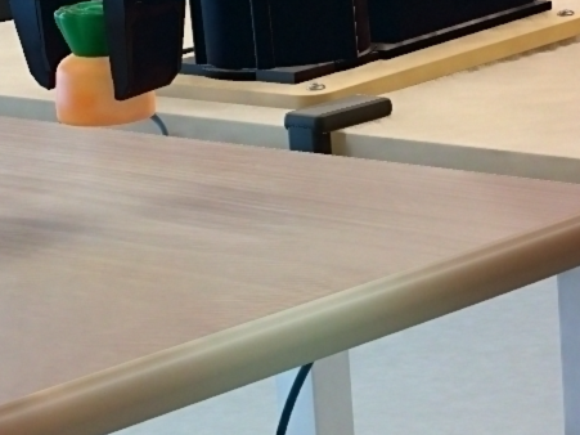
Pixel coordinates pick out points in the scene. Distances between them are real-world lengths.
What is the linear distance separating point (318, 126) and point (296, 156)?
8.3 centimetres

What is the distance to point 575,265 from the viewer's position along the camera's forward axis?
2.790ft

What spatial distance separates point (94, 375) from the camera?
2.326 ft

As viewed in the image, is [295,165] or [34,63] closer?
[34,63]

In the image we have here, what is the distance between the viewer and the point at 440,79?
1.195 meters

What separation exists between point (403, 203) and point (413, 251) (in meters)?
0.073

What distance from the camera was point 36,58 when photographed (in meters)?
0.914

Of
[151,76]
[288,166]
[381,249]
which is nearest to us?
[381,249]

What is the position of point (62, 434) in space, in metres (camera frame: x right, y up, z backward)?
(-0.064, -0.061, -0.692)

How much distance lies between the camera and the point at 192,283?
2.640 feet

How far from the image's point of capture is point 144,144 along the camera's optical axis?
1.043 m

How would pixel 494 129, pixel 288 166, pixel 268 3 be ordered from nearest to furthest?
pixel 288 166 < pixel 494 129 < pixel 268 3

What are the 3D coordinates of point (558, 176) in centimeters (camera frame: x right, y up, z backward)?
(10.9, 1.6, -100.3)

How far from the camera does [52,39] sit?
910 millimetres

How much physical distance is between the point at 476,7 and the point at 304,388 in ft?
1.587

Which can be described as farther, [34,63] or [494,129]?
[494,129]

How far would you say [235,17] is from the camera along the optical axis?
3.872ft

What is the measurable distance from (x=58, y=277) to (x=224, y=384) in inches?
4.40

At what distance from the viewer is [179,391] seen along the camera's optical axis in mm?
722

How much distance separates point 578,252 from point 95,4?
0.201 m

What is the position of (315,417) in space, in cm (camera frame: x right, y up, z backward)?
(1.7, -13.5, -167.4)

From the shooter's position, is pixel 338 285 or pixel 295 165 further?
pixel 295 165

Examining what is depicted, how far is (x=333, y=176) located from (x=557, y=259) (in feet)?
0.443
